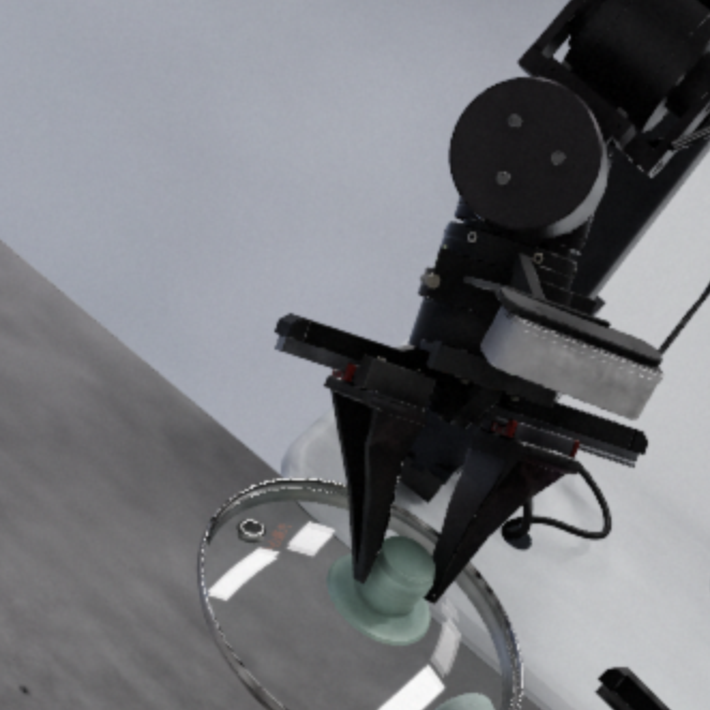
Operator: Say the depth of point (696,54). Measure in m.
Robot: 1.47
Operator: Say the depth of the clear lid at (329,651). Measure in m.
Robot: 1.48
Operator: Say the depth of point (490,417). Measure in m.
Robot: 1.50
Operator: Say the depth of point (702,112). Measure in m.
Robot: 1.49
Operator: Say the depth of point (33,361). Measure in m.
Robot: 1.85
